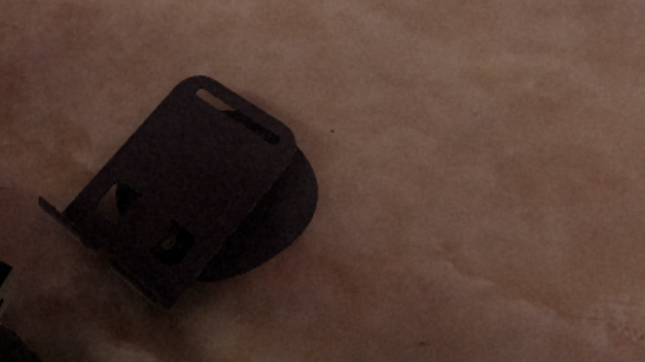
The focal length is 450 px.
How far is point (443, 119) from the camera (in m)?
0.211
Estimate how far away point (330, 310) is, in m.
0.172
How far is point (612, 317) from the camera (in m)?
0.166
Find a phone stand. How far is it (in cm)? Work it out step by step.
Location: (240, 173)
Edges: (110, 264), (283, 124)
Apparent size = √((283 - 110)² + (264 - 124)²) = 223 px
Real size ≈ 8.1 cm
Depth = focal length · real size / apparent size = 450 · 8.1 / 223 = 16.3 cm
